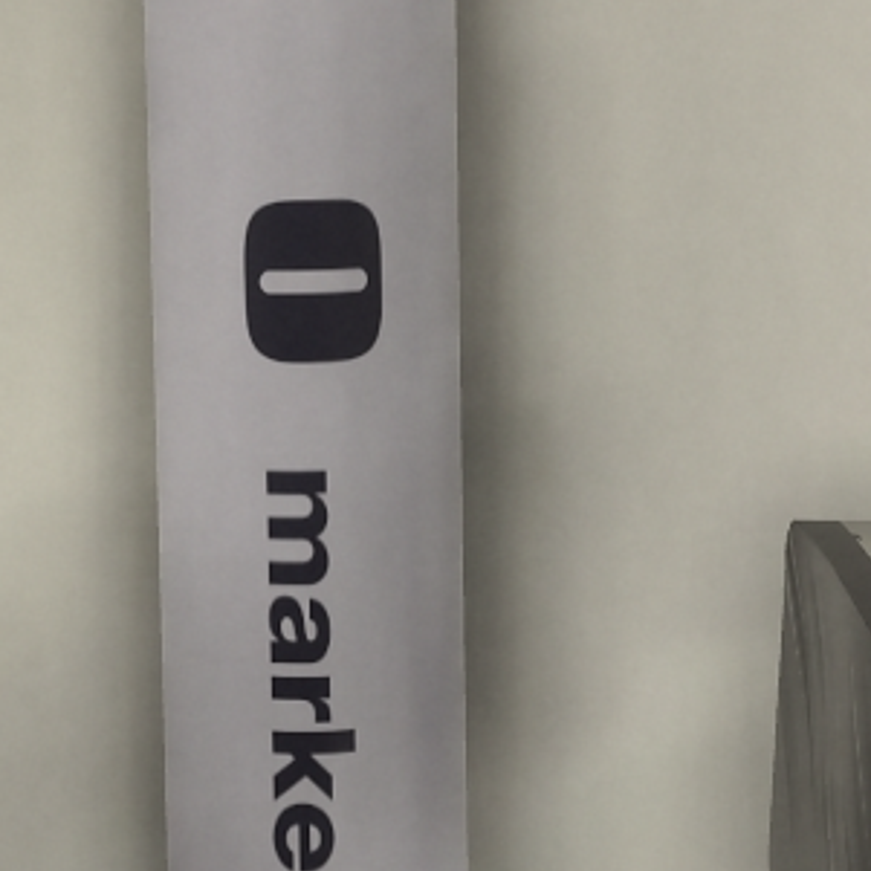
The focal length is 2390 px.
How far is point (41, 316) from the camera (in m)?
0.137
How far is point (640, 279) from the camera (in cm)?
13.7
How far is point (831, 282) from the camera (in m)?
0.137
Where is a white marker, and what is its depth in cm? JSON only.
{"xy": [247, 371], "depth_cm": 12.1}
